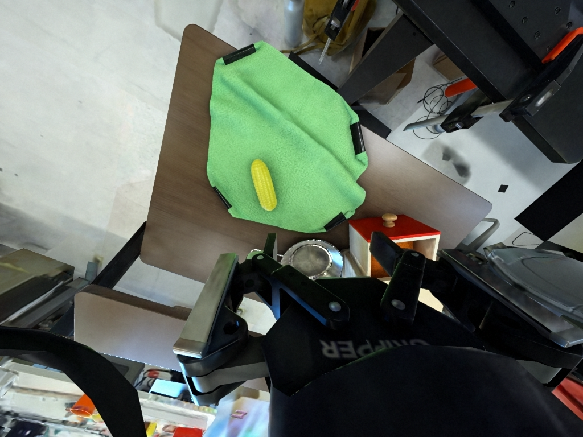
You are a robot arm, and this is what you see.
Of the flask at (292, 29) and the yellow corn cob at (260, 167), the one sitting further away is the flask.
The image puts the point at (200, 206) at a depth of 13.5 in.
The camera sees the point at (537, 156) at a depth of 38.7 in.
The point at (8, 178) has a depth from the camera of 39.4 in.
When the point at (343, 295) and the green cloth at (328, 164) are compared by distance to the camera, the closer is the point at (343, 295).
